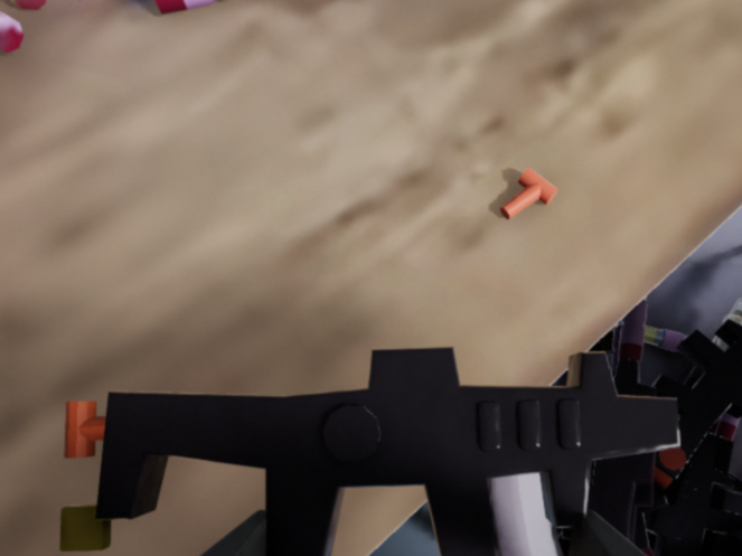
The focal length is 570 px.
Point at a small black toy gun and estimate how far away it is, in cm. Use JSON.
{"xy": [456, 424], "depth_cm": 10.0}
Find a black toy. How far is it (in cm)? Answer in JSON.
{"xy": [701, 406], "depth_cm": 26.5}
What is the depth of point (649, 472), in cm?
24.6
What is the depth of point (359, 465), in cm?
10.0
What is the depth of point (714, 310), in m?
0.332
